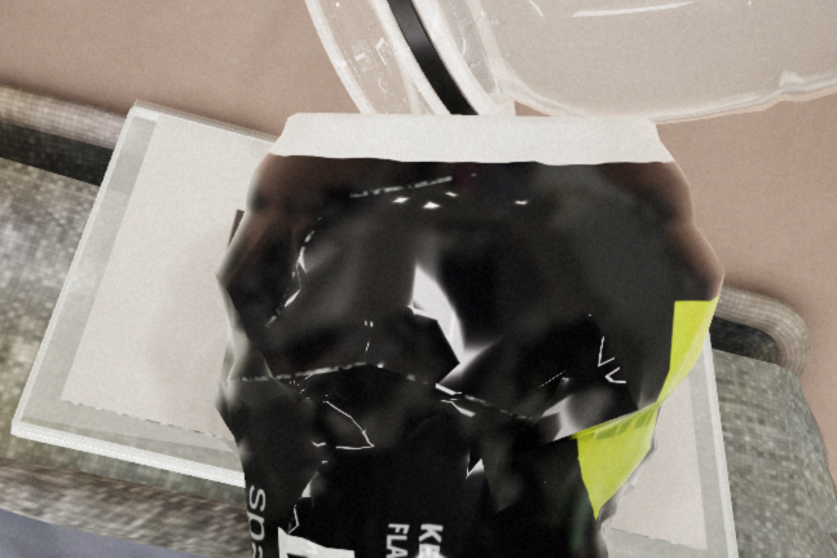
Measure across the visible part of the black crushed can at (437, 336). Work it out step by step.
Real size ~ 5.4 cm
Endpoints: (227, 334), (704, 339)
Size in pixels = sqrt((704 - 227)**2 + (339 - 334)**2) = 477 px
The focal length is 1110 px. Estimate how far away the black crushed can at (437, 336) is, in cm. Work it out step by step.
Distance from the camera = focal length * real size / size in pixels = 1110 * 5.4 / 477 = 12.6 cm
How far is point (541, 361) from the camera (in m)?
0.12
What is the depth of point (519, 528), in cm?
13.0
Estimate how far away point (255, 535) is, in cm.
14.0
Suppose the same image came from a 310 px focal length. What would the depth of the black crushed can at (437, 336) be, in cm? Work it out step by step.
Distance from the camera = focal length * real size / size in pixels = 310 * 5.4 / 477 = 3.5 cm
